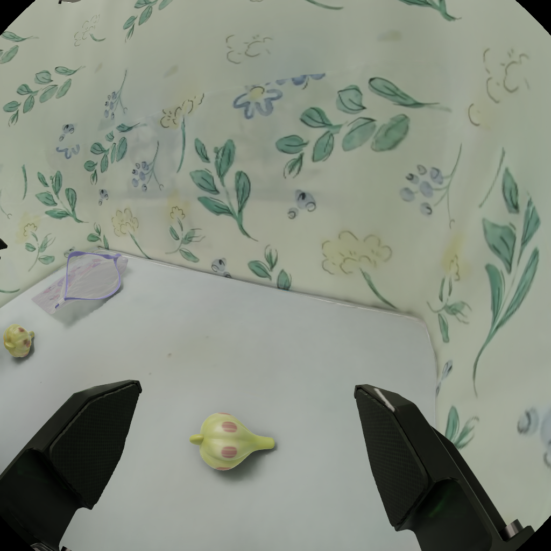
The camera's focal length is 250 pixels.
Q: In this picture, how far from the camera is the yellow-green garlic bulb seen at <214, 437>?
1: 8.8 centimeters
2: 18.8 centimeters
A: 2
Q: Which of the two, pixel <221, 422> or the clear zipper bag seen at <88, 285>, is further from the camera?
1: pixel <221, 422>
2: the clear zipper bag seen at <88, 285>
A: 2
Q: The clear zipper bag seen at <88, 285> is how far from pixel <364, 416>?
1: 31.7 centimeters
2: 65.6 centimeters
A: 2
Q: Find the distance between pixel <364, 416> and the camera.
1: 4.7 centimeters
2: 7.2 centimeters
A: 2
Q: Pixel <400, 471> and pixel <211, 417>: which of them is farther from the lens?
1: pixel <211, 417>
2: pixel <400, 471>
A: 1
